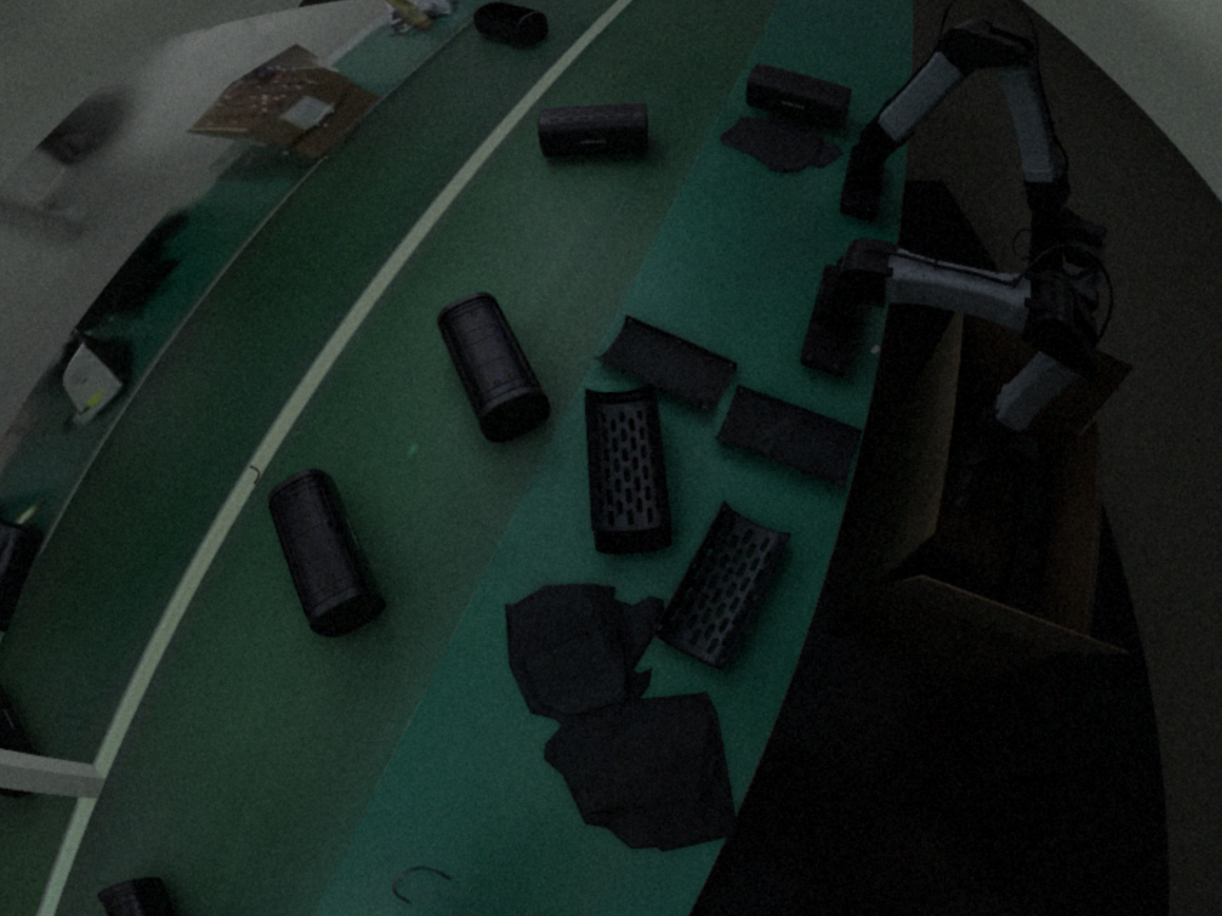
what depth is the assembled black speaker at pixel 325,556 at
About 29.3 in.

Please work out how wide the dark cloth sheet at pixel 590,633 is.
About 6.5 in.

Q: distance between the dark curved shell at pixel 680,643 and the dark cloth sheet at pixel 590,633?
About 4.2 in.

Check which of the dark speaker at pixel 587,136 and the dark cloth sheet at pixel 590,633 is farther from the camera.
The dark speaker.

